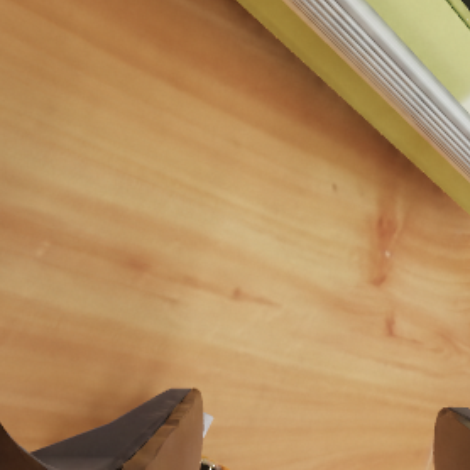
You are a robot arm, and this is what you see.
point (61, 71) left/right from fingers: 5.8 centimetres left
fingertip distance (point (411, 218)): 16.3 centimetres
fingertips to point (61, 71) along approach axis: 8.2 centimetres
